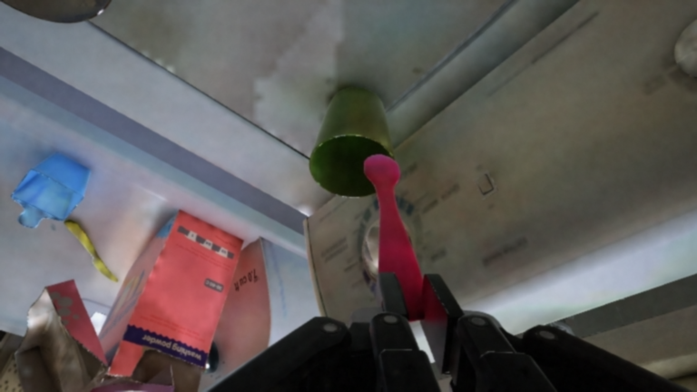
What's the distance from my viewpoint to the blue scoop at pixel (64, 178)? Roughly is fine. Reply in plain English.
It's roughly 47 centimeters from the lens.
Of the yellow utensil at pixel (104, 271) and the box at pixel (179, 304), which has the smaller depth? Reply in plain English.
The box is in front.
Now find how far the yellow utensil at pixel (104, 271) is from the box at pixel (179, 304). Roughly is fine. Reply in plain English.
Roughly 28 centimeters.
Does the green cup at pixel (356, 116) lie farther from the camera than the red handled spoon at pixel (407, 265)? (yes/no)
Yes
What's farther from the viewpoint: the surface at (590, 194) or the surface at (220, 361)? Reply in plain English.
Farther: the surface at (220, 361)
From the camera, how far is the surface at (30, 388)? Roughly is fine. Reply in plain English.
It's 55 centimeters away.
